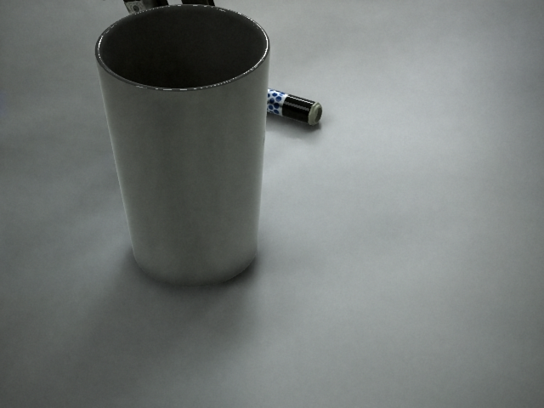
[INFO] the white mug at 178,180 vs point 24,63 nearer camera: the white mug at 178,180
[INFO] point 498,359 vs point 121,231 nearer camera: point 498,359
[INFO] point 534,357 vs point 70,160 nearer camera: point 534,357
